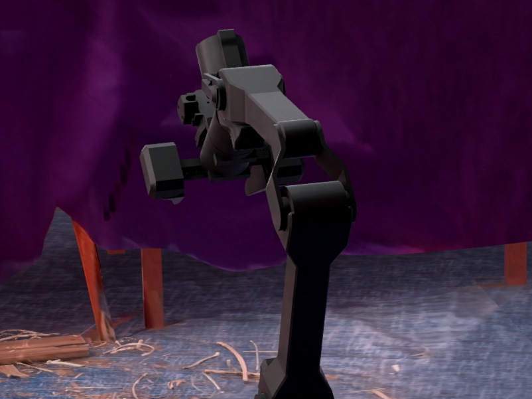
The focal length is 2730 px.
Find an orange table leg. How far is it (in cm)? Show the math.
Pixel: (91, 275)
Edges: (82, 228), (109, 343)
Apparent span = √((109 - 82)² + (343 - 228)²) = 118 px
Physical span ≈ 16.0 cm
Distance = focal length × physical span / apparent span = 2730 × 16.0 / 118 = 370.2 cm
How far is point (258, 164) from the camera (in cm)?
321.5
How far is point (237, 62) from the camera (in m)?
3.099
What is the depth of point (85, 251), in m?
3.535
